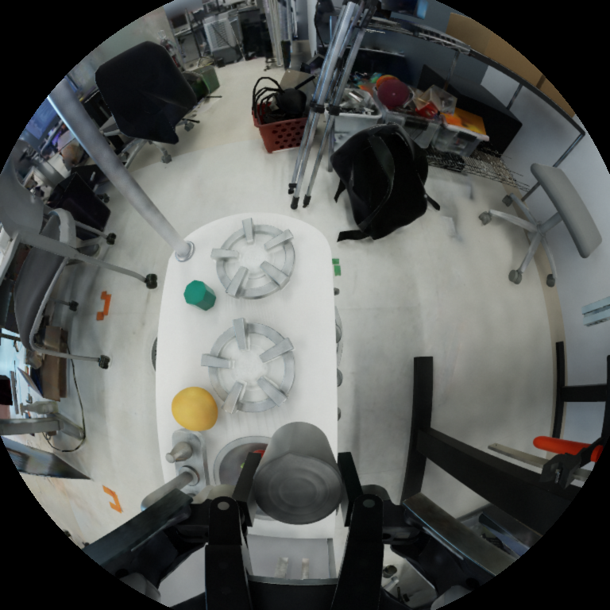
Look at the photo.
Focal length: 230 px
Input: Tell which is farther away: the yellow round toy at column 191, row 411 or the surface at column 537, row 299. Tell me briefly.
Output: Probably the surface at column 537, row 299.
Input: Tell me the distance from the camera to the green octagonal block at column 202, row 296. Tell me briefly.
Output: It's roughly 309 mm from the lens.
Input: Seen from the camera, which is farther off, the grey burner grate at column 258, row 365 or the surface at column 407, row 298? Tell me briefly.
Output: The surface at column 407, row 298 lies farther out.
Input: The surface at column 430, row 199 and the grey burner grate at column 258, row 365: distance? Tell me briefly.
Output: roughly 1020 mm
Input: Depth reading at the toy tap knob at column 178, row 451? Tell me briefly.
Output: About 242 mm from the camera.
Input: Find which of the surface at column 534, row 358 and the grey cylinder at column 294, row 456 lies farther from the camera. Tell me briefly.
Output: That's the surface at column 534, row 358.
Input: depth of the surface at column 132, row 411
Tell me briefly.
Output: 712 mm.
